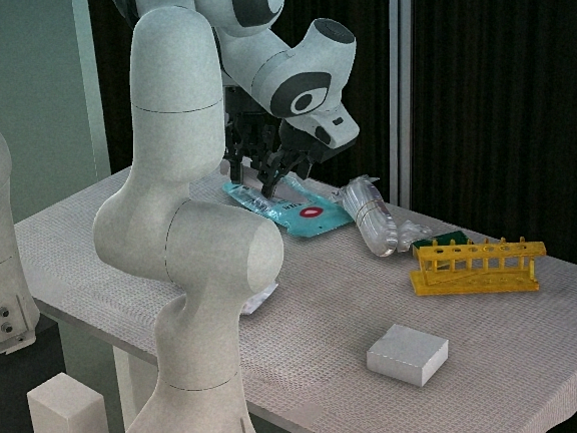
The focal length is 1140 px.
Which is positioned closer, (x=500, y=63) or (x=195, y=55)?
(x=195, y=55)

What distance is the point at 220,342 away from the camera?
147.1 centimetres

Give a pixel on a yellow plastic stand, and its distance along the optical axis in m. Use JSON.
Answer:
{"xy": [438, 279], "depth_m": 1.982}

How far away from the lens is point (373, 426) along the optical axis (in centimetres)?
166.1

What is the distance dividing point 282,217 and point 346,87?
323 millimetres

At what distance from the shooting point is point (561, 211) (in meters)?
2.233

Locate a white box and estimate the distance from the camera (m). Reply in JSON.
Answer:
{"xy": [409, 346], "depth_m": 1.767}

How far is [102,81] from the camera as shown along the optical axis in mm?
2647

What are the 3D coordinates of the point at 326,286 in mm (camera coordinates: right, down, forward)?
(66, 122, 2003)

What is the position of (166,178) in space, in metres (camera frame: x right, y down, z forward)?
(-0.145, -0.045, 1.357)

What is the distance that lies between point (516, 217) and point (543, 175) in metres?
0.106

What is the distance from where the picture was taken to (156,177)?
1360 mm

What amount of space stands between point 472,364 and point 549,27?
66.9 centimetres

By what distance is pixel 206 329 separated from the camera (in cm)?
144.6

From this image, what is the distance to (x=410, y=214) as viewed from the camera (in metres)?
2.216

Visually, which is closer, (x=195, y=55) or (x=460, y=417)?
(x=195, y=55)

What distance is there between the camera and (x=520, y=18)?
207.6cm

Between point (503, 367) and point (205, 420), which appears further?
point (503, 367)

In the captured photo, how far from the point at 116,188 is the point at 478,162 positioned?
29.30 inches
